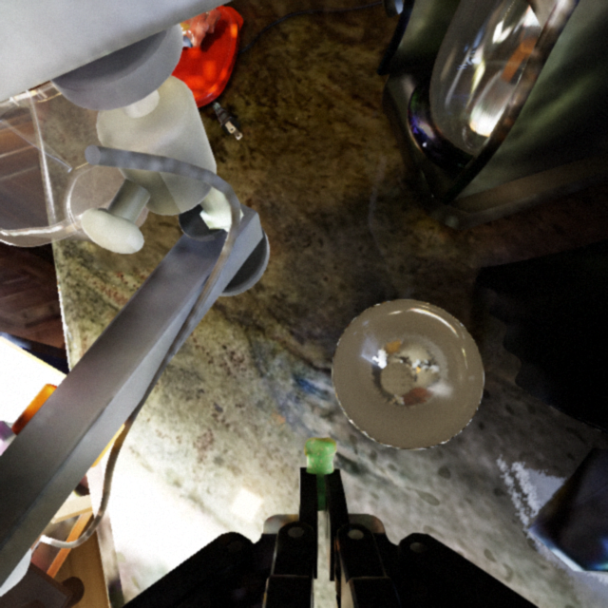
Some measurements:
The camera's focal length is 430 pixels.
> Which lies at a shorter distance from the camera: the small bowl at <395, 394> or the green gummy candy at <319, 450>?
The green gummy candy.
> What is the distance between the camera and the black power cable at <261, 32>? Write numbers in words.
Five hundred twenty millimetres.
> Tell me the distance between the camera and point <157, 41>. Write numbers in words.
Eighty-five millimetres.
> depth from camera for point <185, 350>
Write numbers in words.
Four hundred twenty-nine millimetres.
